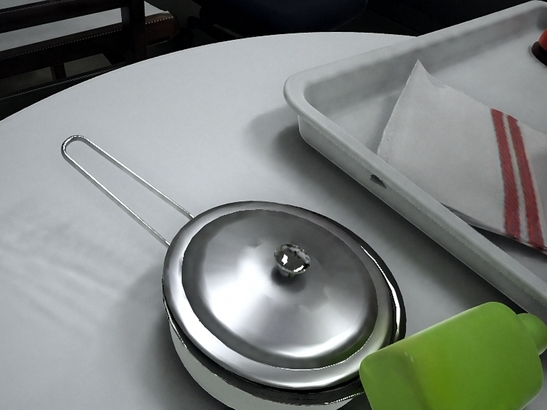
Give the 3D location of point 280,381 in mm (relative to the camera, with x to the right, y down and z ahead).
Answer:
(2, 60, 190)

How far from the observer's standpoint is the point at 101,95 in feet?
1.110

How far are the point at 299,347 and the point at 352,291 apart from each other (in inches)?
1.48

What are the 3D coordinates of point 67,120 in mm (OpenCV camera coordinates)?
(-115, -47, 314)

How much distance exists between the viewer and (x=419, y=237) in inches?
12.23

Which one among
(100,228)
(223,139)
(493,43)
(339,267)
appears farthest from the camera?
(493,43)

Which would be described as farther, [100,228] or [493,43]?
[493,43]

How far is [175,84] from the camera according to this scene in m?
0.366

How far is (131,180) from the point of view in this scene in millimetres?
291

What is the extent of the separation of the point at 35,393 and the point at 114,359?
0.094 ft

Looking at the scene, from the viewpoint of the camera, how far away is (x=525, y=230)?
0.313 m

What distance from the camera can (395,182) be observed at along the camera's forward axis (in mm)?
289

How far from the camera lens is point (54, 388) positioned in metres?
0.203

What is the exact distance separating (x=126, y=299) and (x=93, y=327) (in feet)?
0.060

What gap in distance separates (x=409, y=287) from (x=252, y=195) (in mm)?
97

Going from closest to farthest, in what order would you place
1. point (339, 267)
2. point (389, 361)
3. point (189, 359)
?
point (389, 361) < point (189, 359) < point (339, 267)

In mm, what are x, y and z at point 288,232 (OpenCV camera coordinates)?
(6, 12, 239)

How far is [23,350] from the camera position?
21.1 centimetres

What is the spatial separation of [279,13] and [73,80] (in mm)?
547

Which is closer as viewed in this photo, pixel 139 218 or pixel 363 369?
pixel 363 369

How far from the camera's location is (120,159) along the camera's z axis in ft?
0.986

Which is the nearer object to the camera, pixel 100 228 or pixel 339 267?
pixel 339 267

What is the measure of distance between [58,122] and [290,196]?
0.443ft
